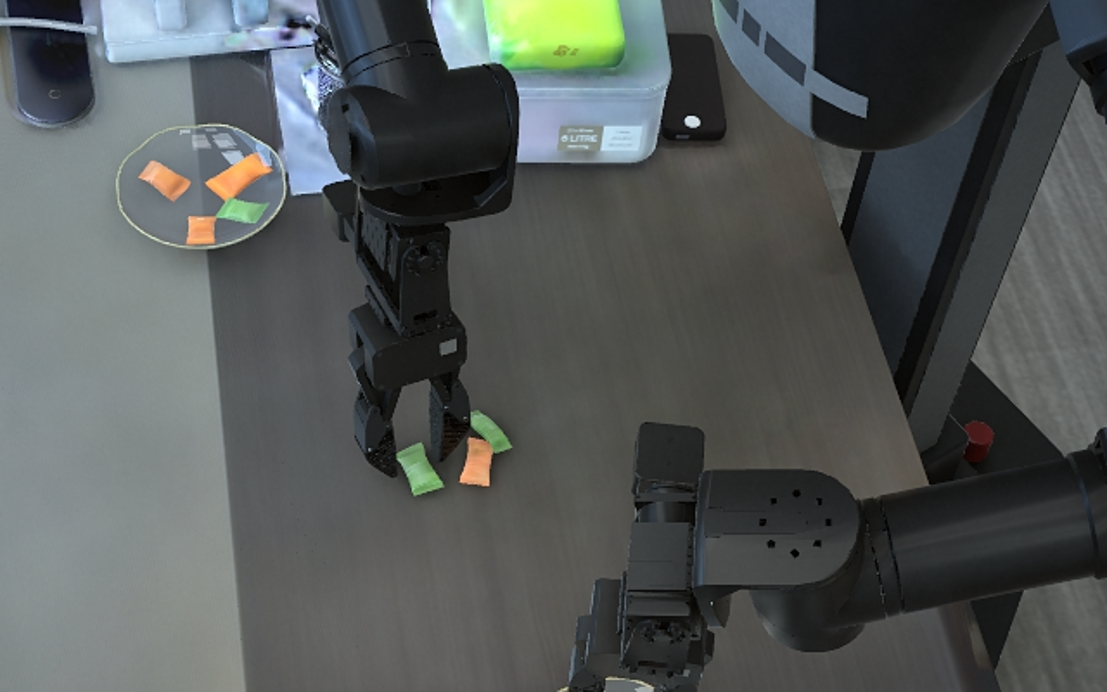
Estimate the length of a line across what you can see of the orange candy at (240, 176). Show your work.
Actual size ≈ 5.0 cm
Opposite edges: (216, 191), (260, 164)
Apparent size = √((260 - 216)² + (191 - 164)²) = 52 px
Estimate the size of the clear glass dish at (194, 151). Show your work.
Actual size ≈ 15.4 cm
Opposite edges: (116, 186), (285, 186)
Apparent size = 285 - 116 = 169 px
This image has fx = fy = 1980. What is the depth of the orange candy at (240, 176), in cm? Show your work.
Depth = focal length · actual size / apparent size = 1980 · 5.0 / 52 = 190.4 cm
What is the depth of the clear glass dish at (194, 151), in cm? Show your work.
Depth = focal length · actual size / apparent size = 1980 · 15.4 / 169 = 180.4 cm
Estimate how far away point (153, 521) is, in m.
1.630
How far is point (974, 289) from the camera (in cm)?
193.1
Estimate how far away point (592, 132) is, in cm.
187.7
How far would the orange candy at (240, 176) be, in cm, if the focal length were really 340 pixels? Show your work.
Depth = focal length · actual size / apparent size = 340 · 5.0 / 52 = 32.7 cm
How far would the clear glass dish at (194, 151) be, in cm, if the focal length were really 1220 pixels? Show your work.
Depth = focal length · actual size / apparent size = 1220 · 15.4 / 169 = 111.2 cm
